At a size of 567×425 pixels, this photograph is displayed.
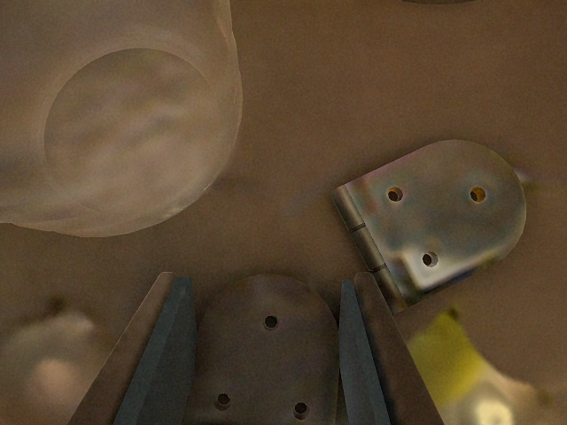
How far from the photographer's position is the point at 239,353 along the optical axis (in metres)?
0.09

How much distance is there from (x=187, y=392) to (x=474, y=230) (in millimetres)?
75

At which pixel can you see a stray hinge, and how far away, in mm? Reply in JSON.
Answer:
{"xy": [438, 197], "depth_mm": 101}

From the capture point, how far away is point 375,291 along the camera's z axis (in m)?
0.08

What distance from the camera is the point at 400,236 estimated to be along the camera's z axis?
3.91 inches

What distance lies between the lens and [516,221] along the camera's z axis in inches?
3.93

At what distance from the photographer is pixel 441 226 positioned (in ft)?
0.33

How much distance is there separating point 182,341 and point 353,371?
0.109 ft

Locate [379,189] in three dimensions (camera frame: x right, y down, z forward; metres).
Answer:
(0.023, -0.006, 0.101)

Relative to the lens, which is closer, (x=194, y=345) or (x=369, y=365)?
(x=369, y=365)

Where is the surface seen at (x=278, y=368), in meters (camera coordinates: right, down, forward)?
(-0.001, 0.035, 0.092)

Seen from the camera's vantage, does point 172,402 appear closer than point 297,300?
Yes

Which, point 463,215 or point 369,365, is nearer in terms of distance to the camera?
point 369,365

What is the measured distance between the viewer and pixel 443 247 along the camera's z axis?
99 millimetres

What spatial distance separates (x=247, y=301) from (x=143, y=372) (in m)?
0.03

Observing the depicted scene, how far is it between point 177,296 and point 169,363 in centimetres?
1.4

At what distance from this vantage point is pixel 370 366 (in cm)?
6.6

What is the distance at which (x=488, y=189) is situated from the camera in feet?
0.33
